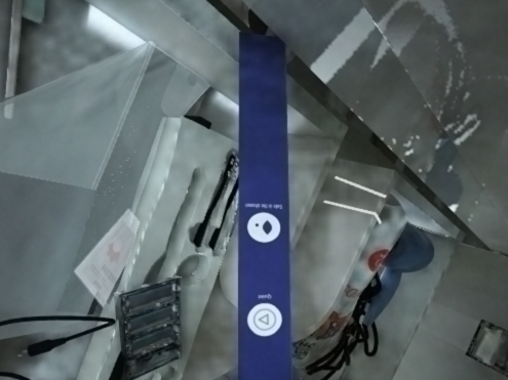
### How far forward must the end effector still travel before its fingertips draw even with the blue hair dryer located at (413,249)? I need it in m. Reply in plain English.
0.274m more.

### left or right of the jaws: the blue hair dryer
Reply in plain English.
It's right for the blue hair dryer.

